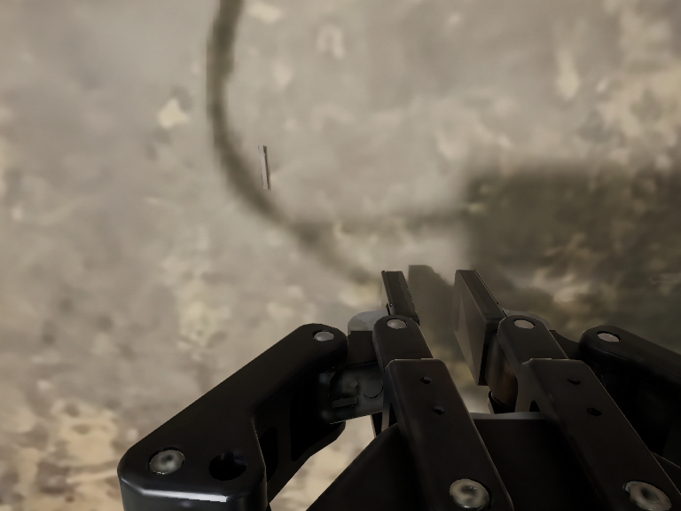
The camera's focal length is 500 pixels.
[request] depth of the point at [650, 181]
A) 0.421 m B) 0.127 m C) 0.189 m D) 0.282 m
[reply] C) 0.189 m
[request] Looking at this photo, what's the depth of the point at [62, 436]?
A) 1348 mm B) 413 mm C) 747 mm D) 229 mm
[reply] D) 229 mm
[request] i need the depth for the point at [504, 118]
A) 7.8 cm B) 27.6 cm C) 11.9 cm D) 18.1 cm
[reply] D) 18.1 cm
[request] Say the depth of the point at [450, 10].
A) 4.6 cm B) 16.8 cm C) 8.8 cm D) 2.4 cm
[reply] B) 16.8 cm
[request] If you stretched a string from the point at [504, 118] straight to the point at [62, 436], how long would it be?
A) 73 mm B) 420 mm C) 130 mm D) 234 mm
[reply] D) 234 mm
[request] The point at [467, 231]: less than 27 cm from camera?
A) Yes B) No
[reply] A) Yes
